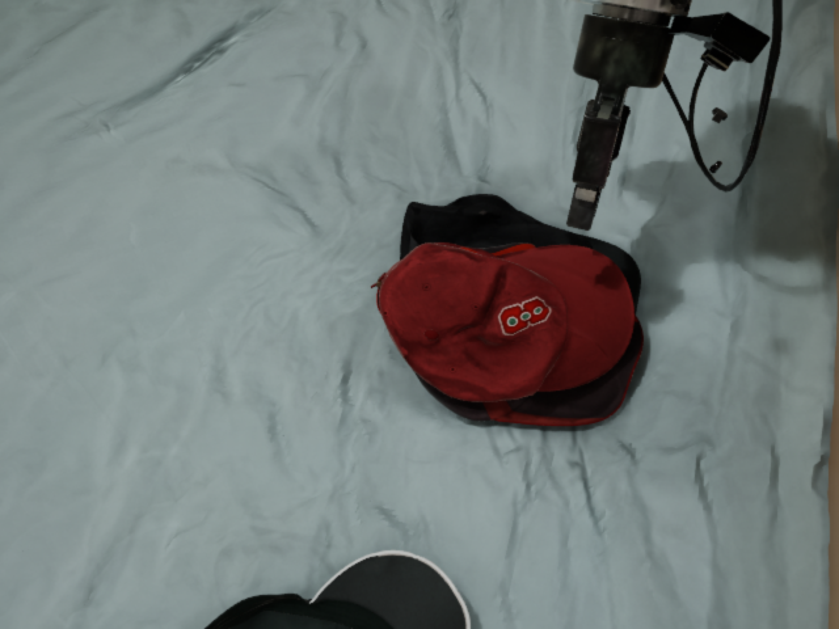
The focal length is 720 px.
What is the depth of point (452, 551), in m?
0.710
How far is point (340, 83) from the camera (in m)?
1.084
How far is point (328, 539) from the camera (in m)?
0.754
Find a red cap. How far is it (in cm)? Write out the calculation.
Location: (468, 347)
Endpoints: (384, 320), (633, 325)
Span in pixels = √((633 - 384)² + (325 - 320)²) = 249 px
Real span ≈ 24.9 cm
Distance = focal length · real span / span in pixels = 720 · 24.9 / 249 = 72.0 cm
